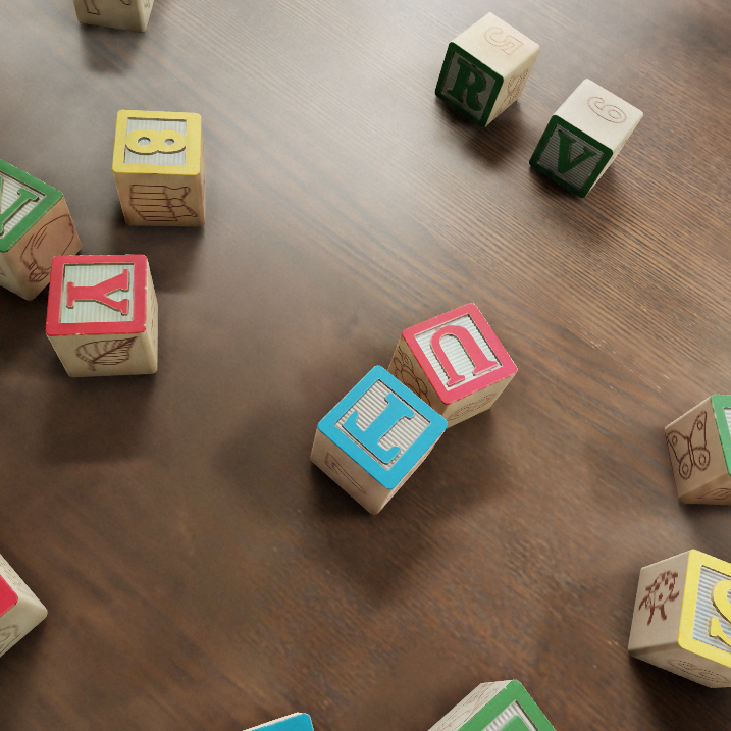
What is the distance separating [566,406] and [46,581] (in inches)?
7.30

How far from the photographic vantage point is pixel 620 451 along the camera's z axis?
255 mm

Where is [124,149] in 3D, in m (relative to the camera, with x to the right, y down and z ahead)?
(-0.085, -0.076, 0.245)

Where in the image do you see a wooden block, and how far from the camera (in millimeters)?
(151, 156), 247 millimeters

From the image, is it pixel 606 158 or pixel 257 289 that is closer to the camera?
pixel 257 289

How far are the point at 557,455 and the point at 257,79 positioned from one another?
0.209 metres

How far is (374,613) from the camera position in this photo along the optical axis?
21.7 cm

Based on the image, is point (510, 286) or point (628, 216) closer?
point (510, 286)

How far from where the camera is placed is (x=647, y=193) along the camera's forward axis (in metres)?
0.316

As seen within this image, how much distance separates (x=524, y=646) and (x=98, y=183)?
0.231 meters

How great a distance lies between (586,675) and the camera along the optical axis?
0.218 meters

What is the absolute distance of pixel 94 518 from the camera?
21.7cm

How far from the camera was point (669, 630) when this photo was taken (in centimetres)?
20.3

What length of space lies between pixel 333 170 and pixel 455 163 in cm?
5.5

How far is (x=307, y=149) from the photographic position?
11.71 inches

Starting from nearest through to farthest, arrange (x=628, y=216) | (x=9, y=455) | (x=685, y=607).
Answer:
(x=685, y=607) → (x=9, y=455) → (x=628, y=216)

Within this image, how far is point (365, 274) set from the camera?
273 millimetres

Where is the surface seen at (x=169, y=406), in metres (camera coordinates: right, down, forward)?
(-0.067, 0.014, 0.237)
